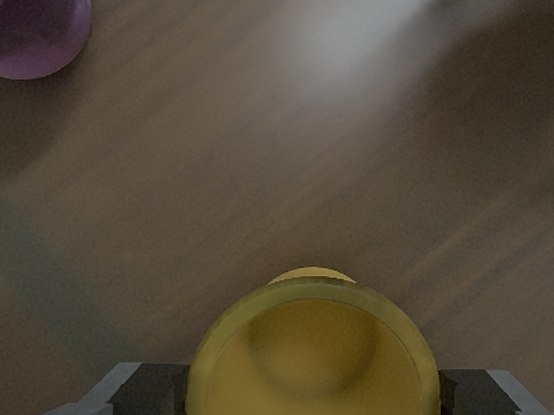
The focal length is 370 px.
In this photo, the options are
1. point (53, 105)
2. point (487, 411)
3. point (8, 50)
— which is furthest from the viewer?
point (53, 105)

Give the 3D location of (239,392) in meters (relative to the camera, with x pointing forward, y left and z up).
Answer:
(0.104, 0.009, -0.049)

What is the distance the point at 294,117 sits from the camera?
0.131m

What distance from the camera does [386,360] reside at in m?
0.105

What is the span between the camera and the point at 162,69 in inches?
5.23

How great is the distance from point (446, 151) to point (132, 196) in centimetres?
11.2

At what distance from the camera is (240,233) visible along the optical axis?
5.32 inches

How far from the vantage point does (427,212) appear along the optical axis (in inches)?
5.14

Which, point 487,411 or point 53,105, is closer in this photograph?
point 487,411

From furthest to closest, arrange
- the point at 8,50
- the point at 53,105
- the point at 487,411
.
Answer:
the point at 53,105
the point at 8,50
the point at 487,411

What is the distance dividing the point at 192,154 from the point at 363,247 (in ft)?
0.226

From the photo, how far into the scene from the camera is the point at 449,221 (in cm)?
13.0

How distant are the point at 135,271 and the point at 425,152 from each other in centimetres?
11.1

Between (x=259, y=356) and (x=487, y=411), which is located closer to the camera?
(x=487, y=411)

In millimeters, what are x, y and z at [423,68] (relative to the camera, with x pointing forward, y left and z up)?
(127, -53, 50)

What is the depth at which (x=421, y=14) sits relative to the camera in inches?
4.95

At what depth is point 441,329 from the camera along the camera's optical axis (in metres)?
0.133

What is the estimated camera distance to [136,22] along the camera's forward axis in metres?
0.132

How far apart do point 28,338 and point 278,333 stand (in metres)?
0.089

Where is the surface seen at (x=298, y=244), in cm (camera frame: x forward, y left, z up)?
(13.4, -0.8, -1.3)

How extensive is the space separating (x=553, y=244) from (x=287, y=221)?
0.098 metres

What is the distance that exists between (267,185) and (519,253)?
95 millimetres
